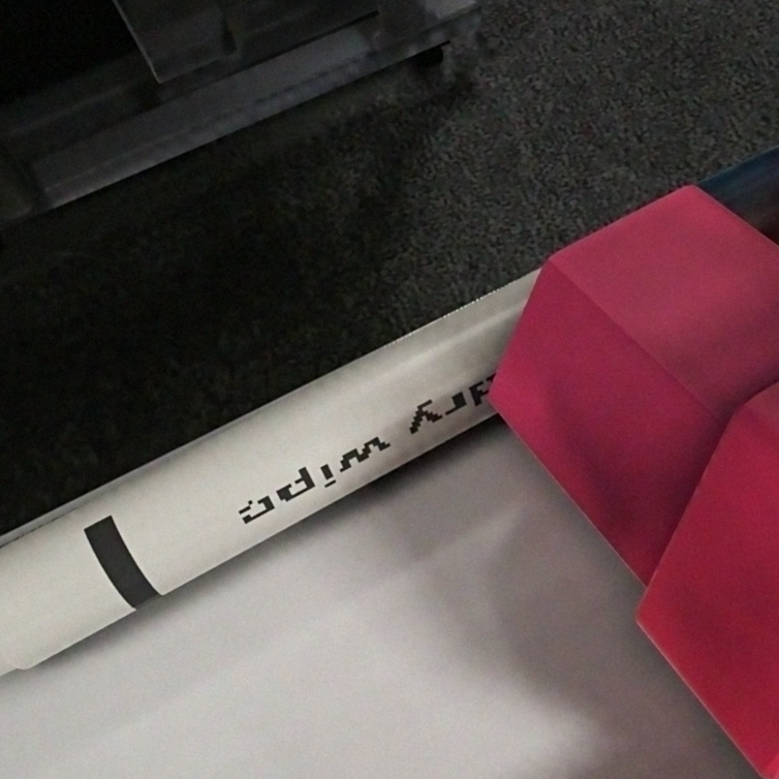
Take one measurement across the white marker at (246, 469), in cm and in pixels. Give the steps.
True span ≈ 1.4 cm
Opposite edges: (226, 430), (278, 531)
Span in pixels = √((278 − 226)² + (531 − 430)²) = 114 px
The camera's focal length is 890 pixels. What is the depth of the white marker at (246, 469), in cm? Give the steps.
Depth = focal length × true span ÷ span in pixels = 890 × 1.4 ÷ 114 = 10.9 cm
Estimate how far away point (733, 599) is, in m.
0.074
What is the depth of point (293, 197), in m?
0.942
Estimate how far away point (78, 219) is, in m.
0.936
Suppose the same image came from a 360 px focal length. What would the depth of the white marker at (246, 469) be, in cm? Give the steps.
Depth = focal length × true span ÷ span in pixels = 360 × 1.4 ÷ 114 = 4.4 cm
